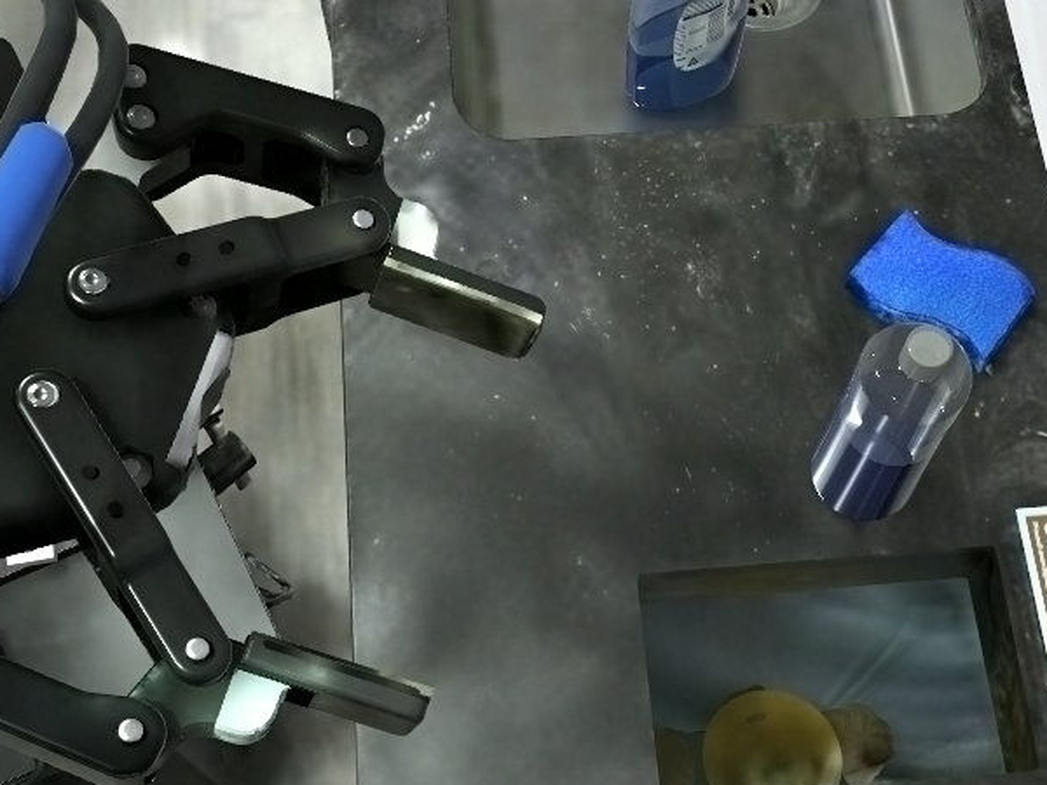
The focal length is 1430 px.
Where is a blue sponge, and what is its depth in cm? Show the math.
Pixel: (897, 285)
Edge pixels: (870, 249), (1013, 327)
Size in the image = sqrt((1013 - 870)^2 + (327 - 249)^2) = 163 px
True size ≈ 10.9 cm
Depth = focal length * true size / size in the image = 1430 * 10.9 / 163 = 95.6 cm
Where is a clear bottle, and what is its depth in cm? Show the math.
Pixel: (880, 473)
Edge pixels: (841, 398), (938, 444)
Size in the image = sqrt((938 - 841)^2 + (444 - 398)^2) = 107 px
True size ≈ 6.1 cm
Depth = focal length * true size / size in the image = 1430 * 6.1 / 107 = 81.5 cm
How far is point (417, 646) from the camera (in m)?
0.88
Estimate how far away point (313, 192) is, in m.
0.33
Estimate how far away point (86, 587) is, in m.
1.00
